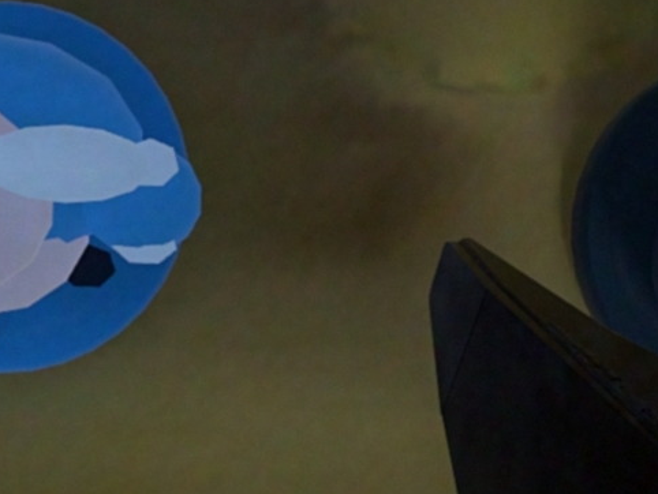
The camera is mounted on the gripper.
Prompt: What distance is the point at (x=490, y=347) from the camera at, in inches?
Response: approx. 5.1 in

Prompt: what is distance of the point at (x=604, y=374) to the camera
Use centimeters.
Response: approx. 10.5 cm

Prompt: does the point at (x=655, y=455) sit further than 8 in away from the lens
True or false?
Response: false

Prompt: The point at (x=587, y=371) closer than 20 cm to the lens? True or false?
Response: true

